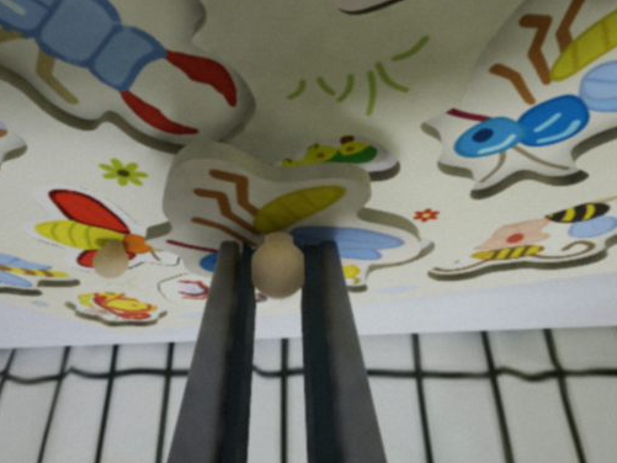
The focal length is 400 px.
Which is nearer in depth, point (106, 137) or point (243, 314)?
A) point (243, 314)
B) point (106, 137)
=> A
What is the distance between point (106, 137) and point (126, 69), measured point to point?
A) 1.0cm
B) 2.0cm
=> B
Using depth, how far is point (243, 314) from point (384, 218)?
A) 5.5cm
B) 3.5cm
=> B
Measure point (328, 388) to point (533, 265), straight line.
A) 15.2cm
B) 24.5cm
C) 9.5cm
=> A
